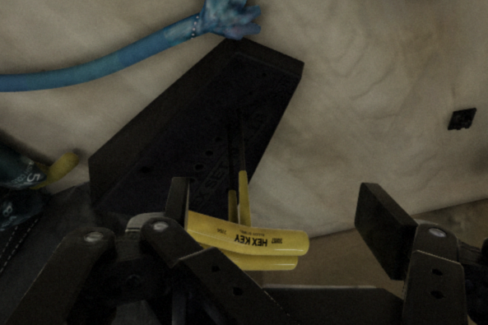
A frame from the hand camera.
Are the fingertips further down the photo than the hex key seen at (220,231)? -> Nope.
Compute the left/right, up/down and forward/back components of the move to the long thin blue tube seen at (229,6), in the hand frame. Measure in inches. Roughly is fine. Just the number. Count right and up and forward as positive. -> [-1, +3, +2]
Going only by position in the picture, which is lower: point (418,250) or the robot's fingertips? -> Point (418,250).
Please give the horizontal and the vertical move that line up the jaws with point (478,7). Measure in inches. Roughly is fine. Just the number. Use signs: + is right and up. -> [+5, +3]
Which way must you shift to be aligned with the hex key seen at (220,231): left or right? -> left
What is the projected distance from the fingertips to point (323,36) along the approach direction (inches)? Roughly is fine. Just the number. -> 4
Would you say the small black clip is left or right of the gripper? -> right
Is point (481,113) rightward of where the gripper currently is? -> Yep.
